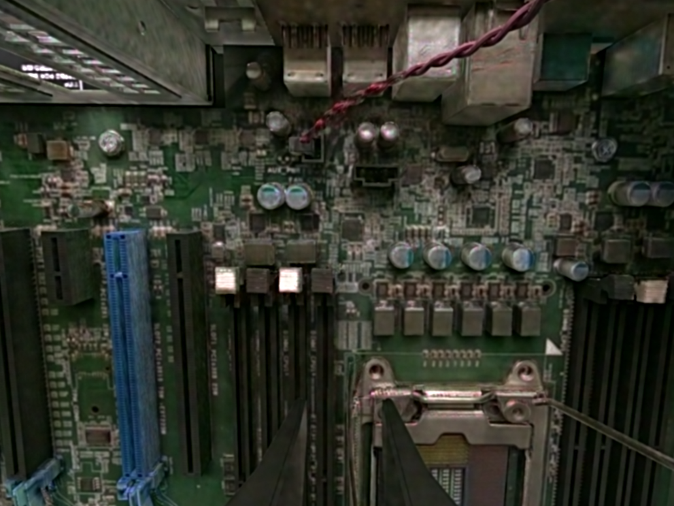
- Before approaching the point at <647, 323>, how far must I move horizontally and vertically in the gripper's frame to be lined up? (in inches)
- You'd move 4.3 inches to the right and 0.7 inches up.
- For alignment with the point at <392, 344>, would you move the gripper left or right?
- From what I can see, right.
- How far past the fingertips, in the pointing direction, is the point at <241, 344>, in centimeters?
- About 2.5 centimeters.
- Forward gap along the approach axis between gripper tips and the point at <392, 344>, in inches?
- The point at <392, 344>: 1.2 inches.
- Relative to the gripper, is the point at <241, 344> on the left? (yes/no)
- yes
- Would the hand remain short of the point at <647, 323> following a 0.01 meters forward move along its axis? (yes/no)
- yes
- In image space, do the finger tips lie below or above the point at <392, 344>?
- The finger tips appear below the point at <392, 344> in the image.
